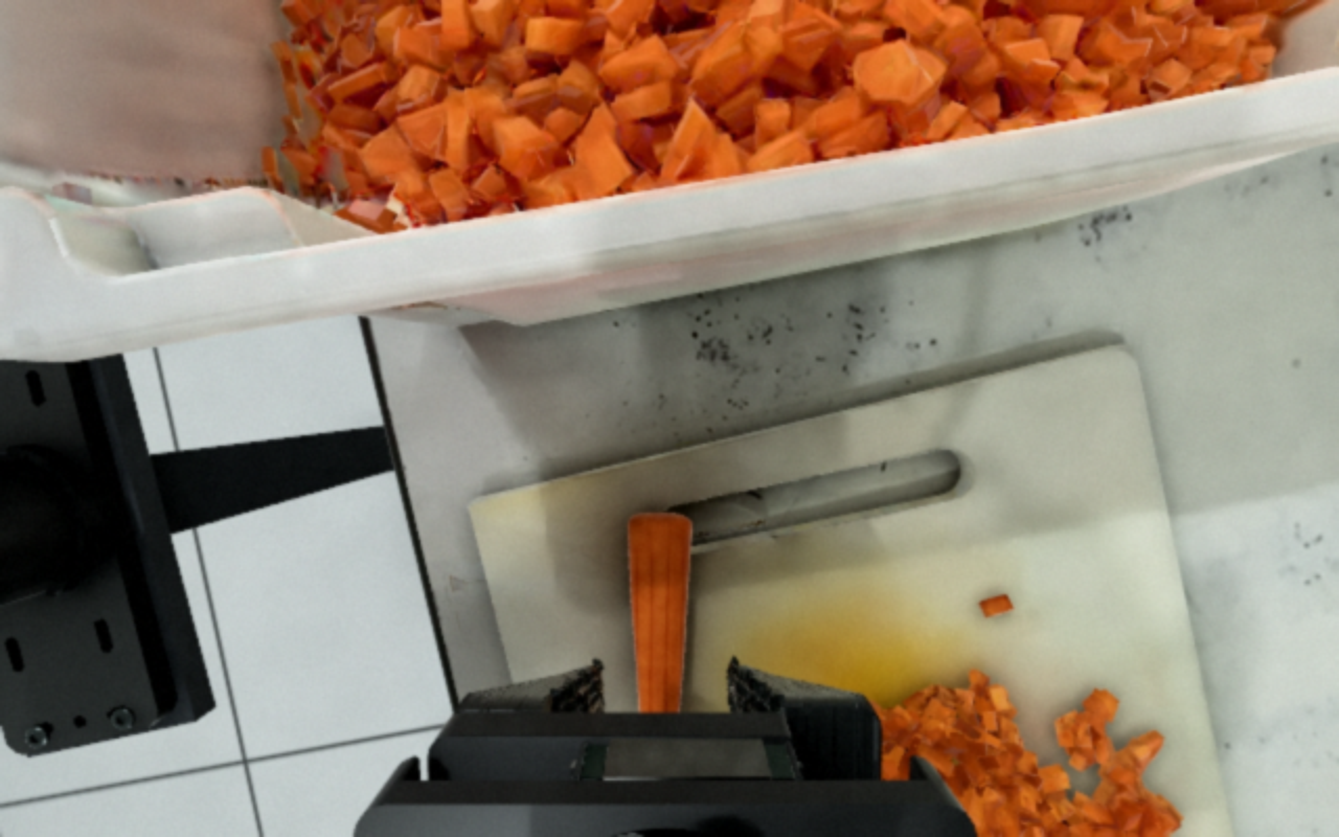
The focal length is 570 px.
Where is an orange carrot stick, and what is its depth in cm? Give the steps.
Pixel: (651, 561)
Edges: (631, 612), (685, 612)
Size in the image = 685 - 631 = 54 px
Physical size: about 2.3 cm
Distance = focal length * physical size / size in the image = 570 * 2.3 / 54 = 24.3 cm
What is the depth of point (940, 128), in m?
0.135
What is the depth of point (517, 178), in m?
0.147
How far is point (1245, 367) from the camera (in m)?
0.267
